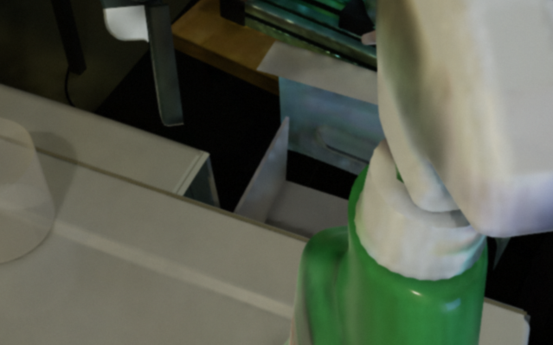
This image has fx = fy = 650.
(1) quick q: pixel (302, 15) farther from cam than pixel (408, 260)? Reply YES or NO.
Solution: YES
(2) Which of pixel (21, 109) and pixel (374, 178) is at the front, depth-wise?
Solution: pixel (374, 178)
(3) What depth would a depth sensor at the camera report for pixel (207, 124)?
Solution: about 184.5 centimetres
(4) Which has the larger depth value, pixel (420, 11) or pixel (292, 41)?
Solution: pixel (292, 41)
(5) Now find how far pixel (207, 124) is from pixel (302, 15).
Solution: about 103.5 centimetres
